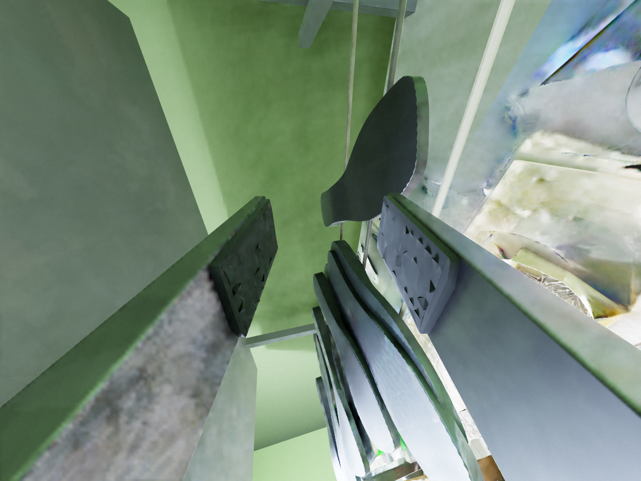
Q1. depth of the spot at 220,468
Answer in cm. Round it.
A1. Around 55 centimetres.

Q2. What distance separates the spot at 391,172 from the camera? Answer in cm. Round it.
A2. Around 15 centimetres.

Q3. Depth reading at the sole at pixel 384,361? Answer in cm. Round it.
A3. Around 18 centimetres.

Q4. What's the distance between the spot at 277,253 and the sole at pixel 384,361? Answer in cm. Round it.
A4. Around 83 centimetres.

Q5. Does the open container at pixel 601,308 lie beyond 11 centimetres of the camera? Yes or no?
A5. Yes.

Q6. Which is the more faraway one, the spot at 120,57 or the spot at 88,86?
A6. The spot at 120,57.

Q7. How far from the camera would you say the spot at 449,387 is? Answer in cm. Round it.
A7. Around 41 centimetres.

